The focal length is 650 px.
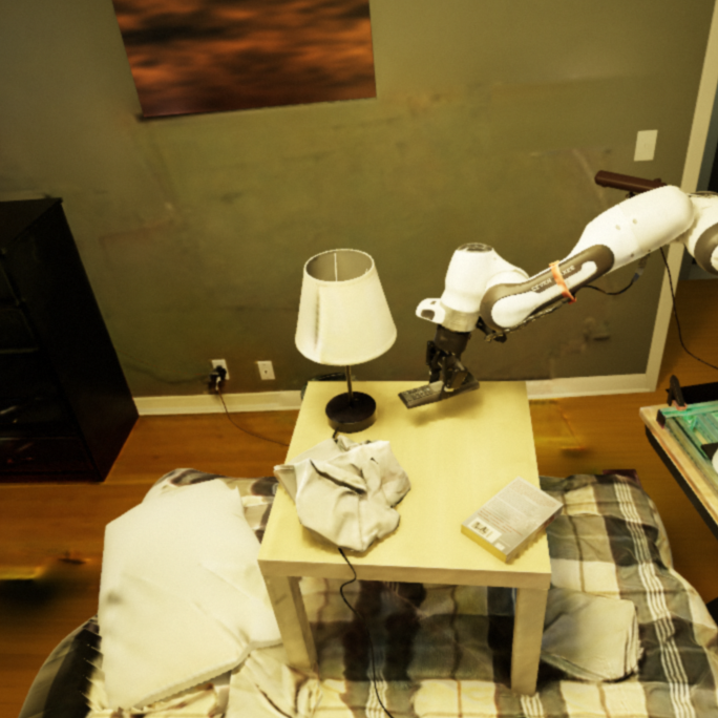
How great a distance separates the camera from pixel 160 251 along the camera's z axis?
2.884 m

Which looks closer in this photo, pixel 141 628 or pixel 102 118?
pixel 141 628

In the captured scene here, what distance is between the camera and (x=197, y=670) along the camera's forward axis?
1.464 m

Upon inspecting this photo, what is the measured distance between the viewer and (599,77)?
2360mm

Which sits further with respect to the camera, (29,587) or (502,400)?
(29,587)

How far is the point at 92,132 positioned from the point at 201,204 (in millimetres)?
497

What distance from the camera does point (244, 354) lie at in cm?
318.3

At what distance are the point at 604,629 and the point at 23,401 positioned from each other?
2332 millimetres

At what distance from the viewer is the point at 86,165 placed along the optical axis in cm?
267.3

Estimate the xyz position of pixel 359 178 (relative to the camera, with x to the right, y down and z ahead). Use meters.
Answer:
(0.002, -0.727, 2.625)

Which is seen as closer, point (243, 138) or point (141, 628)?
point (141, 628)

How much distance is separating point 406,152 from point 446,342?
1383mm

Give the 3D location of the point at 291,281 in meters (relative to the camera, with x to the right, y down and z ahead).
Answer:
(-0.304, -0.347, 2.927)

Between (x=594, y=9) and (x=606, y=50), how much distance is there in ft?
0.480

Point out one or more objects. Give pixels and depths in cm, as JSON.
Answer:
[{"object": "grey folded cloth", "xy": [570, 627], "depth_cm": 150.2}, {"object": "white pillow", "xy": [193, 539], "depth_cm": 168.7}, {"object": "black remote control", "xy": [422, 397], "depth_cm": 147.0}, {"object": "table lamp", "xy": [340, 293], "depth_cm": 128.5}, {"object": "paperback book", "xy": [499, 529], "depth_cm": 123.7}, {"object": "grey crumpled cloth", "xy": [368, 488], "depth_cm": 130.3}]

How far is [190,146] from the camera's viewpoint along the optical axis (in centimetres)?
259.5

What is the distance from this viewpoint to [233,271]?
9.569ft

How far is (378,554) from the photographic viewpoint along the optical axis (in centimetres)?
125.1
